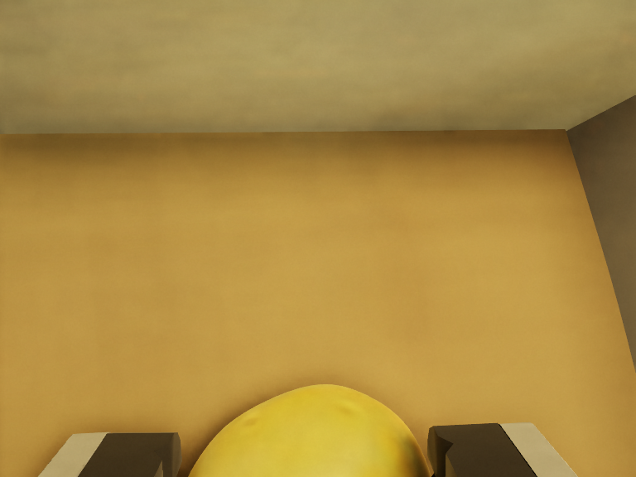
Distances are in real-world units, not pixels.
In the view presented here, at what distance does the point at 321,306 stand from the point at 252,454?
4.0cm

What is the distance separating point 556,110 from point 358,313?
6.8 centimetres

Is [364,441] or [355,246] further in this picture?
[355,246]

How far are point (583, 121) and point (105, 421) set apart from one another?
5.11 inches

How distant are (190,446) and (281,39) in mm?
71

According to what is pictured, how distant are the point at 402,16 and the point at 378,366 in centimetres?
6.7

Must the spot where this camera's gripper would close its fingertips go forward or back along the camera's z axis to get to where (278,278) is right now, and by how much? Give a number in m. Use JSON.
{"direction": "forward", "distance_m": 0.027}

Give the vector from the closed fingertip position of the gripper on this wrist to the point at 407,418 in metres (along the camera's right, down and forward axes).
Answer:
(0.020, 0.001, 0.029)

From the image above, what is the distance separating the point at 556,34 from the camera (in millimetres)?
98

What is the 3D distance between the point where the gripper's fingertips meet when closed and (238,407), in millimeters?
23

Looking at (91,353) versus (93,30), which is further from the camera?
(91,353)

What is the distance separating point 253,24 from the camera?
82mm

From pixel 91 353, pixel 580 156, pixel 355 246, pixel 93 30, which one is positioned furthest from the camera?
pixel 580 156

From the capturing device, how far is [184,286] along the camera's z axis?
109 millimetres

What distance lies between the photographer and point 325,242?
0.120m

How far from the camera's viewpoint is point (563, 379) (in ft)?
0.429

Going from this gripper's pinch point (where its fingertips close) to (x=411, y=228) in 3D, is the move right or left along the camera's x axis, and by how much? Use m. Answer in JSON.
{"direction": "right", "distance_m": 0.022}

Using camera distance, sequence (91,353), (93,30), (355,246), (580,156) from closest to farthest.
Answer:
(93,30) < (91,353) < (355,246) < (580,156)

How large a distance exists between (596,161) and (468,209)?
3.9 centimetres

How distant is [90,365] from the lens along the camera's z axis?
0.331ft

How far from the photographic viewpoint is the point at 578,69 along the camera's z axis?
0.115 meters

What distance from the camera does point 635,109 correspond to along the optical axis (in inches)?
5.27

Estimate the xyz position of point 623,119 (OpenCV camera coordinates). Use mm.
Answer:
(72, -28, 137)

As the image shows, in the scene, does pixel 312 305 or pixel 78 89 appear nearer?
pixel 78 89

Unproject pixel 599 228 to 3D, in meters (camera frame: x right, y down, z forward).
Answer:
(0.071, -0.002, 0.146)

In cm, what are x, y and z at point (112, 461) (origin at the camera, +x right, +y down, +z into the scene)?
(-2.6, 2.8, 7.4)

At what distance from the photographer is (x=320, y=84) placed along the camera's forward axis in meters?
0.105
